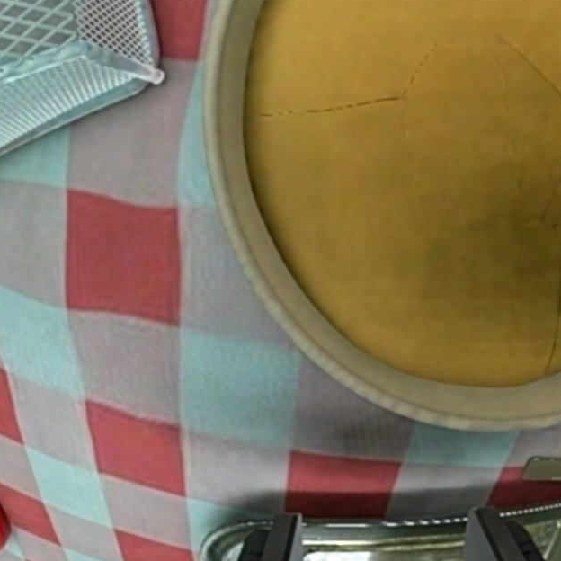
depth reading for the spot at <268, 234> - 8 centimeters
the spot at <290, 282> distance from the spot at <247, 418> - 9 centimeters
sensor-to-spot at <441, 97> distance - 7 centimeters
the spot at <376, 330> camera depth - 8 centimeters
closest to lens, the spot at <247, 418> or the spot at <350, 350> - The spot at <350, 350>
